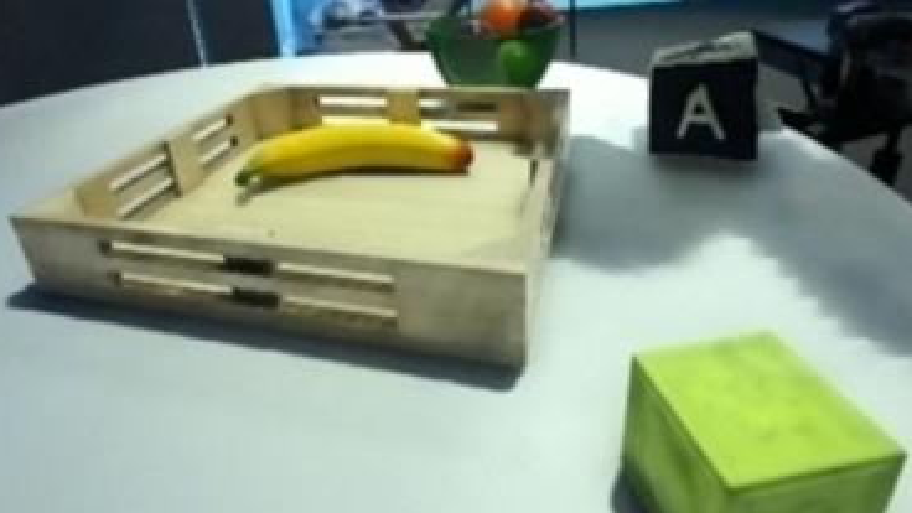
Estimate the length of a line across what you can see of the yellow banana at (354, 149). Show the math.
Physical size ~ 16.5 cm
Opposite edges: (253, 157), (463, 141)
Size in the image = sqrt((463 - 253)**2 + (157 - 141)**2) = 211 px
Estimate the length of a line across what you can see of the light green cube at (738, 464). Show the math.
Physical size ~ 7.9 cm
Opposite edges: (636, 488), (884, 431)
Size in the image = sqrt((884 - 636)**2 + (488 - 431)**2) = 254 px
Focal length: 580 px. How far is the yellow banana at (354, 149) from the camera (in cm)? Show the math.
Distance = focal length * physical size / size in the image = 580 * 16.5 / 211 = 45.4 cm
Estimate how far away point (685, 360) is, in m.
0.198
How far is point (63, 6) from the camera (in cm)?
141.8
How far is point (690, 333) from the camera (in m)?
0.287
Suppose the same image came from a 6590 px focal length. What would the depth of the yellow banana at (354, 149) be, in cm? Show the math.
Distance = focal length * physical size / size in the image = 6590 * 16.5 / 211 = 515.3 cm
